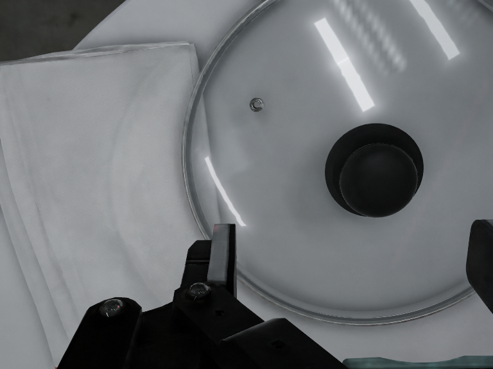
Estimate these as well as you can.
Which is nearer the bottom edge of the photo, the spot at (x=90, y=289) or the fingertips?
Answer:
The spot at (x=90, y=289)
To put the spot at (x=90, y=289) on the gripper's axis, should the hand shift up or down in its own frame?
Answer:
Down
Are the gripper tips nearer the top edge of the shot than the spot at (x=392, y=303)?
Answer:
Yep
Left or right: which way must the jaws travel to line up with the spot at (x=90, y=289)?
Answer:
Left
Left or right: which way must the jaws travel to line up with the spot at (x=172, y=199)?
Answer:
Left
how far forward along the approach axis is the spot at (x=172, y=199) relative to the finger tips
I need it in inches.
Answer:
7.5 in
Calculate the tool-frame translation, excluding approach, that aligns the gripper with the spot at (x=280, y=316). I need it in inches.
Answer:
Left by 0.2 in; down by 6.3 in
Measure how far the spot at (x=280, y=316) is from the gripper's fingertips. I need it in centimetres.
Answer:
24.5 cm
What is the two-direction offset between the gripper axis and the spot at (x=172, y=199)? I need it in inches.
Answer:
Left by 3.2 in; down by 2.6 in
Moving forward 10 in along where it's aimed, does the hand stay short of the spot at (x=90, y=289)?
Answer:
Nope
